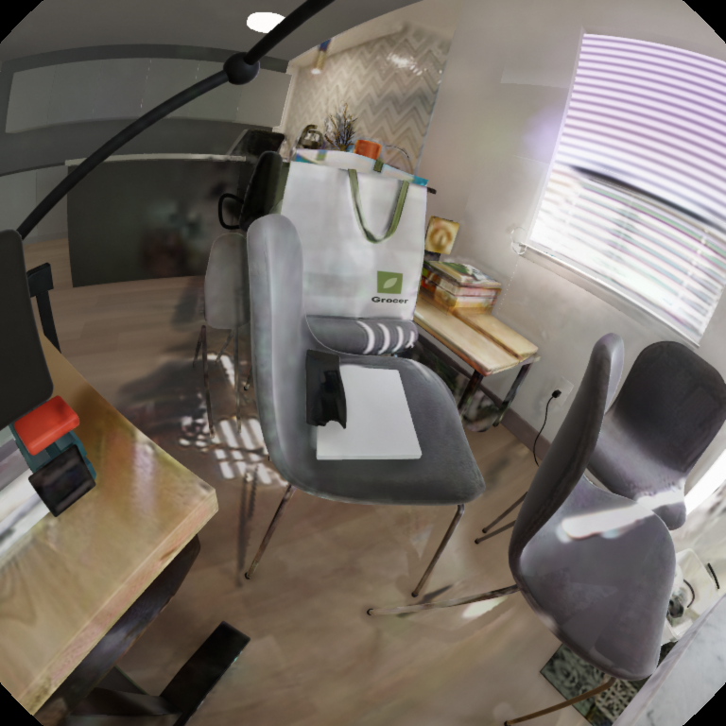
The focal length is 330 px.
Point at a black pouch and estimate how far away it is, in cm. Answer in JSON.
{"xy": [326, 388], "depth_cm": 69.0}
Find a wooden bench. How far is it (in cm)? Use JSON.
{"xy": [485, 350], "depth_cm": 114.9}
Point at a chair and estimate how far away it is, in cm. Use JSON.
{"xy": [278, 386], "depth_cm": 59.1}
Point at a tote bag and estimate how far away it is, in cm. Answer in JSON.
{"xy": [382, 214], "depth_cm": 87.6}
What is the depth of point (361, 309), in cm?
104.0
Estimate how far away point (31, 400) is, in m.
0.126
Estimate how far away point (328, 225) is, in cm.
83.7
